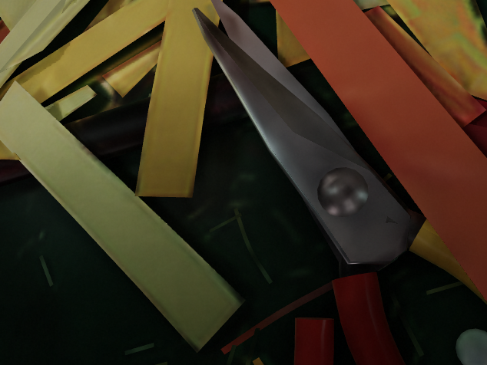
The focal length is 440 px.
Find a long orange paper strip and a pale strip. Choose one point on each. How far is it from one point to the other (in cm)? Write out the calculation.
Long orange paper strip: at (454, 164), depth ≈ 10.5 cm
Pale strip: at (183, 283), depth ≈ 12.4 cm
Gap across the image ≈ 7.7 cm
Depth gap = 12.4 − 10.5 = 1.9 cm
Straight-line distance = √(gap across the image² + depth gap²) = √(7.7² + 1.9²) = 7.9 cm
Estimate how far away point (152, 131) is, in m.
0.131
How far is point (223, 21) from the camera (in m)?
0.137
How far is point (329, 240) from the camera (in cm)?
11.3
